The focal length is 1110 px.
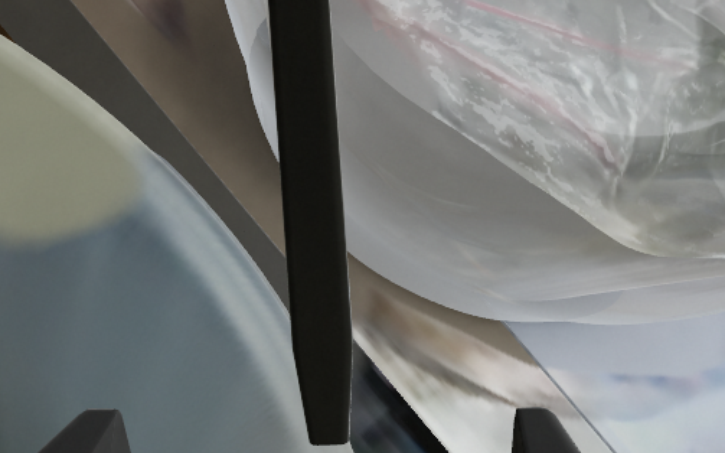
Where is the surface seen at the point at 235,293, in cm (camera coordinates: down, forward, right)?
(1.8, 29.6, -3.4)

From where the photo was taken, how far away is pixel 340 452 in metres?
0.28

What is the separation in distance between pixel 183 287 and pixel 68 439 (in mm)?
219

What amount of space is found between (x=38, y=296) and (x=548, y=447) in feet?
0.90

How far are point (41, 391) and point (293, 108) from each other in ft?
0.87

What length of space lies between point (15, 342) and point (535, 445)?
289mm

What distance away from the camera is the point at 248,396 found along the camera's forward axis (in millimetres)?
298

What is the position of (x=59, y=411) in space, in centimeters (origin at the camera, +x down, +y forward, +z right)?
(5.8, 34.9, -9.4)

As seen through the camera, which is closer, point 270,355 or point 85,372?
point 270,355

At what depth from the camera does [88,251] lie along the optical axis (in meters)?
0.32

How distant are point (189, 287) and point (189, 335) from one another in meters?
0.01

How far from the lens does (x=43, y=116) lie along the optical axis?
304 mm

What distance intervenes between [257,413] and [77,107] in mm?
94

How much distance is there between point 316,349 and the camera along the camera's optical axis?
0.12 m

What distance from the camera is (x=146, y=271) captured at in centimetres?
31.2

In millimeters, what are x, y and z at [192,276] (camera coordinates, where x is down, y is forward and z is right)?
(14, 303, -46)

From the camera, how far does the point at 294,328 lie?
0.12 meters

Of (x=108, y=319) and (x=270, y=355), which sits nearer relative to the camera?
(x=270, y=355)

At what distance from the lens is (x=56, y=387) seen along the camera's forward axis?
34.7cm

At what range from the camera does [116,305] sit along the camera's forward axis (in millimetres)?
322
